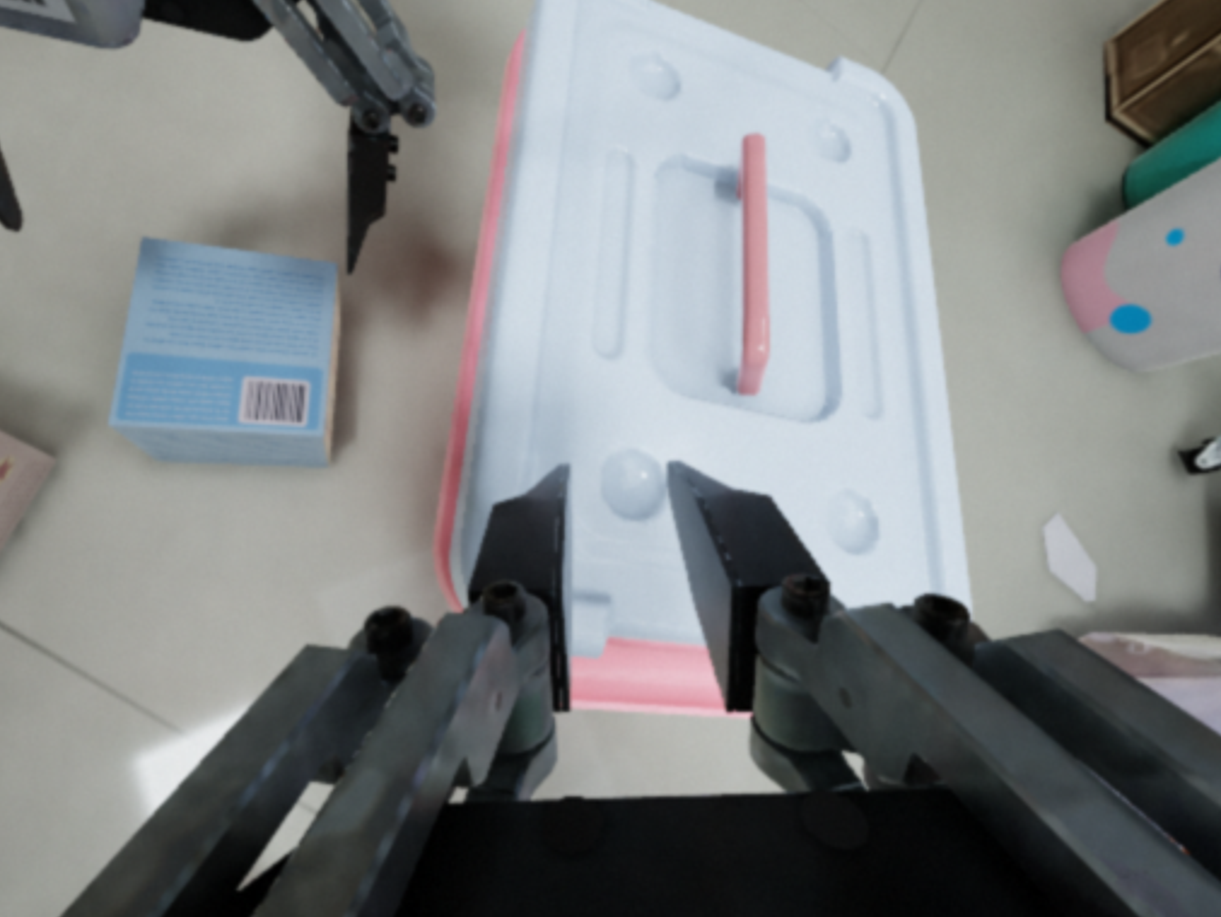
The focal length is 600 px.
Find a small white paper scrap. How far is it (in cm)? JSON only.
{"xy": [1055, 534], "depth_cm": 50.3}
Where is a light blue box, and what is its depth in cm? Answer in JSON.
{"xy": [230, 365], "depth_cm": 27.4}
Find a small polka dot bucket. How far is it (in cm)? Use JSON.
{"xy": [1137, 298], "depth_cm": 54.4}
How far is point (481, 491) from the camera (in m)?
0.18
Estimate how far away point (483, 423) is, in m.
0.18
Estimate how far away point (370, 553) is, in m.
0.34
